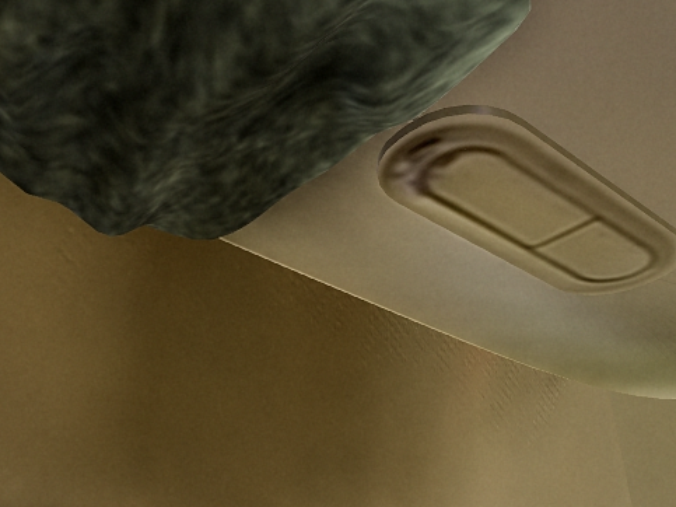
Input: How far is the small flush button seen at (587,242) from where the picture was taken in cm?
Output: roughly 22.9cm
Input: Guess how far the large flush button seen at (480,189) is from the lens. In cm, please.
Output: roughly 20.5cm
Input: What's the distance to the point at (219,395) from the camera position in cm?
Output: roughly 35.8cm
